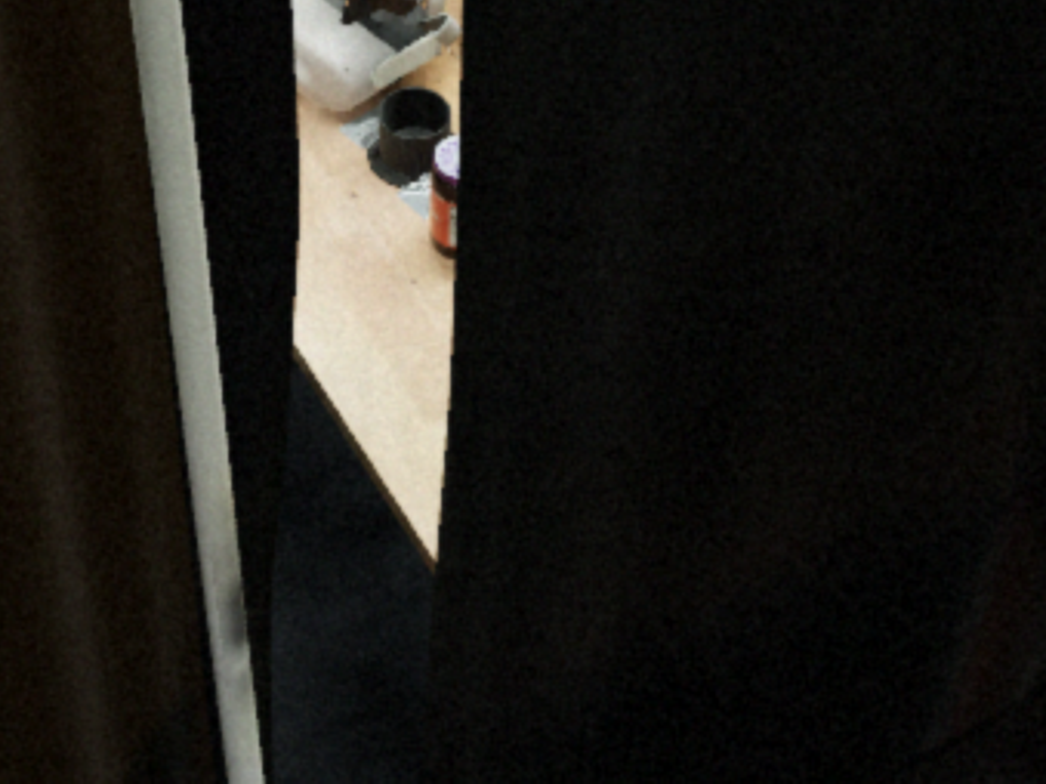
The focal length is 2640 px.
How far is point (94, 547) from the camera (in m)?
2.022
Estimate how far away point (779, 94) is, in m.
1.972
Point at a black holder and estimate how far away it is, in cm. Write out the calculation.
Location: (415, 137)
Edges: (379, 176), (435, 93)
Span in pixels = √((435 - 379)² + (176 - 93)²) = 100 px
Actual span ≈ 11.0 cm
Distance from the camera = focal length · actual span / span in pixels = 2640 · 11.0 / 100 = 290.4 cm
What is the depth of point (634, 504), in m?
2.302
